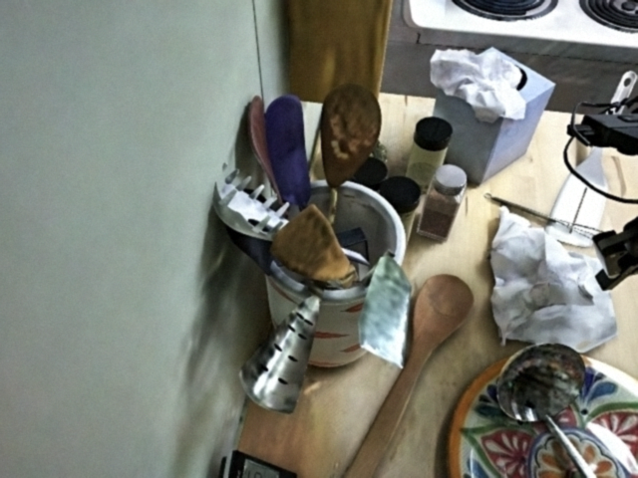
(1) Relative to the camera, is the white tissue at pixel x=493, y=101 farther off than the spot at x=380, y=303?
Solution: Yes
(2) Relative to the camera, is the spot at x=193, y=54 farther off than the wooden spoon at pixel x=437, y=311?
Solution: No
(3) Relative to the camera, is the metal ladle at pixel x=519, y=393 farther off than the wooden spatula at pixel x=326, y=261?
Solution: Yes
